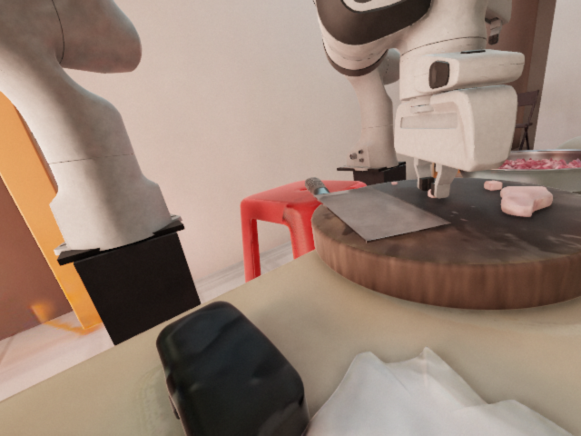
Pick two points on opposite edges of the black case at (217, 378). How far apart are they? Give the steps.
True size ≈ 5.9 cm
Edges: (168, 390), (288, 361)
Size in pixels = √((288 − 168)² + (390 − 361)²) = 123 px
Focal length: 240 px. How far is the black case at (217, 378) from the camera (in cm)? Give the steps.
Depth = focal length × true size ÷ size in pixels = 240 × 5.9 ÷ 123 = 11.5 cm
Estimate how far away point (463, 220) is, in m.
0.25
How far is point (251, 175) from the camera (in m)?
1.28
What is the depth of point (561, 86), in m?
1.51
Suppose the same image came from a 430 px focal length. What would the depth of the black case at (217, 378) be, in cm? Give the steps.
Depth = focal length × true size ÷ size in pixels = 430 × 5.9 ÷ 123 = 20.6 cm
